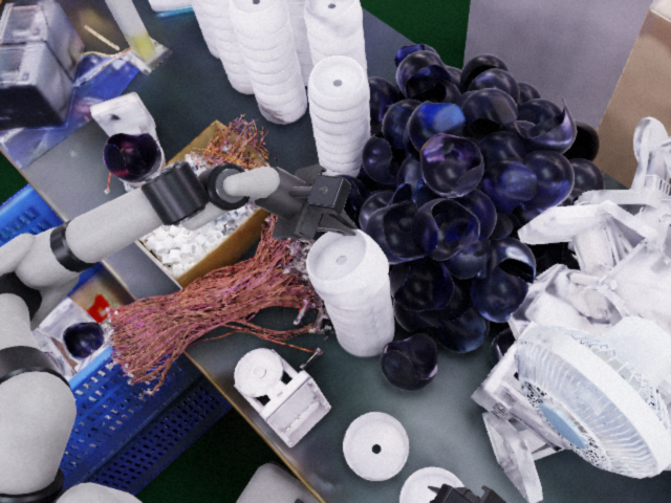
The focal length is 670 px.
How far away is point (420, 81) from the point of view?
1.30m

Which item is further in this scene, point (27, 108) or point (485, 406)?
point (27, 108)

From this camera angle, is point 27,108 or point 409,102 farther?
point 27,108

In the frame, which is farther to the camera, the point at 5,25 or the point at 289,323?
the point at 5,25

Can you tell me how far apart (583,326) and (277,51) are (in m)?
0.74

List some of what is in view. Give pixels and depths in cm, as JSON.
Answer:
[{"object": "white fan", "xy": [626, 375], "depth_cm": 78.0}, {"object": "stacked cup", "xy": [358, 269], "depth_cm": 87.7}, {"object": "dark dome cover", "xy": [459, 171], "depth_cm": 112.9}]

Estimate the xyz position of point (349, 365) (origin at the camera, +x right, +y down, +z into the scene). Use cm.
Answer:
(2.6, 20.9, 122.2)

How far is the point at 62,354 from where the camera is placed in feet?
5.75

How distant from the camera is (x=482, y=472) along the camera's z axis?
1120 mm

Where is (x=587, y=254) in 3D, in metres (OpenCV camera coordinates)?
(0.416, 0.004, 1.097)

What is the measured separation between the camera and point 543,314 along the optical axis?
109.5 centimetres

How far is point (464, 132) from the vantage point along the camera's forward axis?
1174 millimetres

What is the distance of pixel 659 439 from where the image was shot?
703mm

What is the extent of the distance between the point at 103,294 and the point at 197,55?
70.2cm

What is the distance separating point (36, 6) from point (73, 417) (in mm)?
1183

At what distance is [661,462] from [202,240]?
871 millimetres

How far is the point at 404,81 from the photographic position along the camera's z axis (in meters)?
1.23

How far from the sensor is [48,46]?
146.1 centimetres
